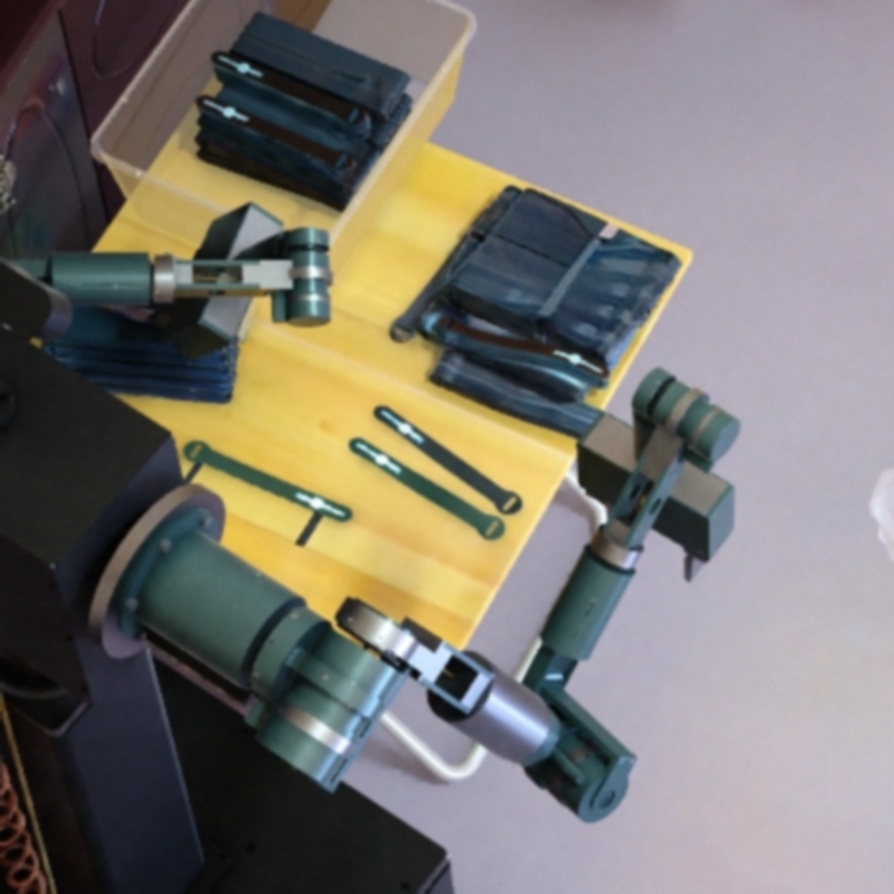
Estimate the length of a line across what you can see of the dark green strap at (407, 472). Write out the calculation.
Actual span ≈ 20.2 cm
Endpoints: (353, 437), (502, 535)
Span in pixels = √((502 - 353)² + (535 - 437)²) = 178 px
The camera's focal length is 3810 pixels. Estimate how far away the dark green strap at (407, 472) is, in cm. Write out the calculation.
Depth = focal length · actual span / span in pixels = 3810 · 20.2 / 178 = 432.4 cm
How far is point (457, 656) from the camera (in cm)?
329.4
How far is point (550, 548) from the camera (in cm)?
461.7
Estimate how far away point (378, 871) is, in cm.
412.4
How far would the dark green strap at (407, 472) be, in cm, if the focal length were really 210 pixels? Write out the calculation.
Depth = focal length · actual span / span in pixels = 210 · 20.2 / 178 = 23.8 cm
